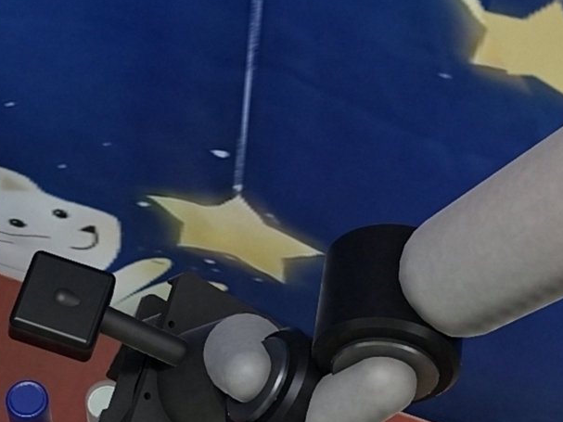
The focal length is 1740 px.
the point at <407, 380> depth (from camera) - 28.7 inches
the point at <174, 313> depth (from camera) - 34.3 inches
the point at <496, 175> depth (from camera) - 27.5 inches
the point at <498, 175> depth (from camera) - 27.4 inches
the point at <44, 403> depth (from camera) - 39.6 inches
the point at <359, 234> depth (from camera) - 29.7 inches
